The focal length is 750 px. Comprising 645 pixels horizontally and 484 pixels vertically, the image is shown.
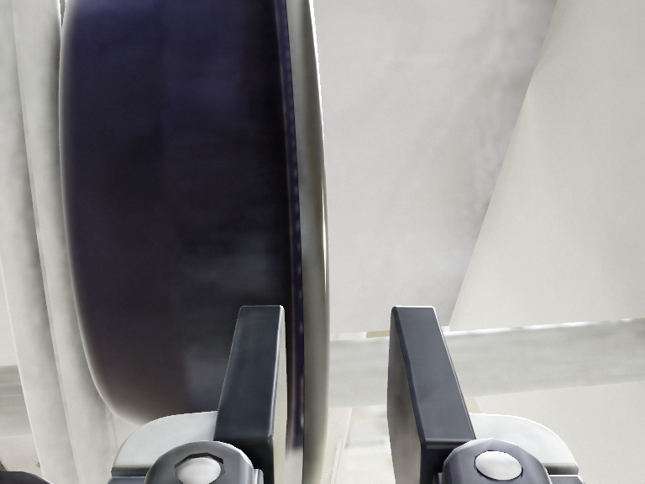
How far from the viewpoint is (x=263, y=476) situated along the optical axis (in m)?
0.09

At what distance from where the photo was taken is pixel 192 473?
0.08m

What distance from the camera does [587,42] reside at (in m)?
0.41

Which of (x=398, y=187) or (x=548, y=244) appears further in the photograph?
(x=398, y=187)

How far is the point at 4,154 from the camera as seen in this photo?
181 millimetres

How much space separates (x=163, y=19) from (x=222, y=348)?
70mm

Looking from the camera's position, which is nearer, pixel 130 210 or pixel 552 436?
pixel 552 436

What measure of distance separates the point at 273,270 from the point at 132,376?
46 millimetres

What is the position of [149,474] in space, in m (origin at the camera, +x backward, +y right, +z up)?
(-0.079, -0.018, -0.024)

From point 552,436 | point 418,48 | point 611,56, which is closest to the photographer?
point 552,436

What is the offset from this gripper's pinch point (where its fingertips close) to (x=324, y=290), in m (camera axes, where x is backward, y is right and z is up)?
(-0.013, -0.002, 0.011)

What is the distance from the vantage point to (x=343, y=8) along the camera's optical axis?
0.43 meters

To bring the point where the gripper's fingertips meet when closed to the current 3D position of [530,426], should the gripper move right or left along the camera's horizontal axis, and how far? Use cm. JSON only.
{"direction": "right", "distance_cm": 2.4}

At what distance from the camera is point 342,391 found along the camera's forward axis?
0.33 meters

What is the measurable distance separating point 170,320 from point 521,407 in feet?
1.41

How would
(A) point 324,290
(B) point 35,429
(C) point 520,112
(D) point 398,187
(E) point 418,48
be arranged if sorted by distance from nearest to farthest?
(A) point 324,290 → (B) point 35,429 → (E) point 418,48 → (C) point 520,112 → (D) point 398,187

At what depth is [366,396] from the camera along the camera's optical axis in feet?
1.10

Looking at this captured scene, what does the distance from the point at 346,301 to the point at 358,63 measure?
250 millimetres

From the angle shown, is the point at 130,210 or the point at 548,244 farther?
the point at 548,244

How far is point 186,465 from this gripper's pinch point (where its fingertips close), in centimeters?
4.8

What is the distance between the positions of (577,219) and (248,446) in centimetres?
38.3

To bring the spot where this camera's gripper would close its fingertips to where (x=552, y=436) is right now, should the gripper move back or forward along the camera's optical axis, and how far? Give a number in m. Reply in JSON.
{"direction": "back", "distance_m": 0.033}

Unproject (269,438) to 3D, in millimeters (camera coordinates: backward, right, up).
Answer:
(-89, -6, -23)

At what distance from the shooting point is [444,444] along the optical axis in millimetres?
87

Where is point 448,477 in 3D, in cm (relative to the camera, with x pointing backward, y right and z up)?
(-7.8, 1.3, -2.5)

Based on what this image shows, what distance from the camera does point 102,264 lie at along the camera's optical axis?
0.519 ft

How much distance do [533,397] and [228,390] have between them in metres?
0.45
